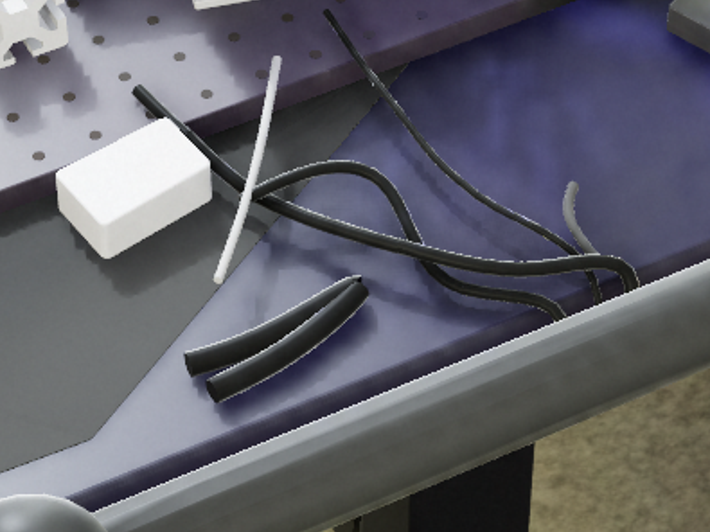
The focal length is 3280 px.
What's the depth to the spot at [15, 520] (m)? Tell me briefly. The z-distance from the camera to the spot at [15, 520] is 0.88 m.
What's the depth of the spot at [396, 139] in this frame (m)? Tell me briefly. The spot at [396, 139] sits 1.33 m from the camera.
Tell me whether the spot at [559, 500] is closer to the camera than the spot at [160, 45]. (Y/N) N
